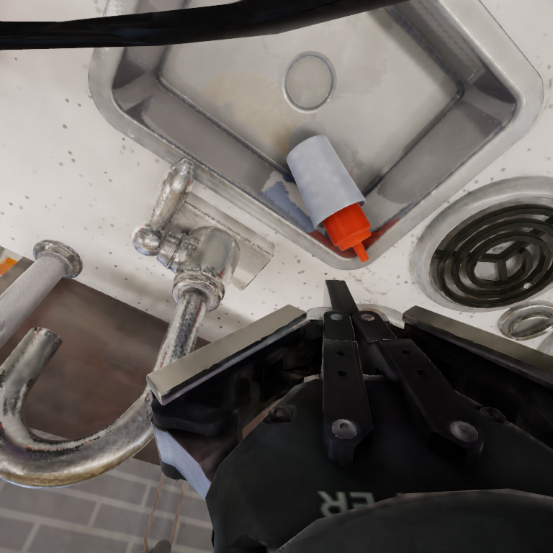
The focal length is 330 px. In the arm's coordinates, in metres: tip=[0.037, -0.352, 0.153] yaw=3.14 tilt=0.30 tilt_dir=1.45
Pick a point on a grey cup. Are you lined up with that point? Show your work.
Grey cup: at (331, 193)
Spot straight below the gripper: (322, 189)
Gap right in the picture ≈ 0.007 m
Gap up in the picture ≈ -0.001 m
Picture right, in the arm's axes = (cos(yaw), sin(yaw)) = (cos(3.14), sin(3.14)) = (-1.000, 0.002)
Picture up, in the arm's axes = (-sin(yaw), cos(yaw)) = (-0.002, -1.000)
Move = gap right · picture right + gap up · picture up = 0.007 · (-1.000, 0.002) + (-0.001) · (-0.002, -1.000) = (-0.007, 0.001) m
Target = tip + move = (0.037, -0.352) + (-0.007, 0.001) = (0.030, -0.351) m
Distance to move = √((-0.007)² + 0.001²) = 0.007 m
Lined up (within 0.02 m)? 0.007 < 0.02, so yes
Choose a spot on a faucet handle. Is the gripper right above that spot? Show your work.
Faucet handle: at (147, 237)
Spot straight below the gripper: (322, 189)
Gap right in the picture ≈ -0.124 m
Gap up in the picture ≈ -0.009 m
Picture right, in the arm's axes = (cos(yaw), sin(yaw)) = (cos(3.14), sin(3.14)) = (-1.000, 0.002)
Picture up, in the arm's axes = (-sin(yaw), cos(yaw)) = (-0.002, -1.000)
Move = gap right · picture right + gap up · picture up = -0.124 · (-1.000, 0.002) + (-0.009) · (-0.002, -1.000) = (0.124, 0.009) m
Target = tip + move = (0.037, -0.352) + (0.124, 0.009) = (0.161, -0.343) m
Distance to move = √(0.124² + 0.009²) = 0.124 m
Lined up (within 0.02 m)? 0.124 ≥ 0.02, so no
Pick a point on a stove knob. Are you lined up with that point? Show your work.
Stove knob: at (527, 327)
Spot straight below the gripper: (322, 189)
Gap right in the picture ≈ 0.208 m
Gap up in the picture ≈ -0.133 m
Picture right, in the arm's axes = (cos(yaw), sin(yaw)) = (cos(3.14), sin(3.14)) = (-1.000, 0.002)
Picture up, in the arm's axes = (-sin(yaw), cos(yaw)) = (-0.002, -1.000)
Move = gap right · picture right + gap up · picture up = 0.208 · (-1.000, 0.002) + (-0.133) · (-0.002, -1.000) = (-0.208, 0.133) m
Target = tip + move = (0.037, -0.352) + (-0.208, 0.133) = (-0.171, -0.219) m
Distance to move = √((-0.208)² + 0.133²) = 0.247 m
Lined up (within 0.02 m)? 0.247 ≥ 0.02, so no
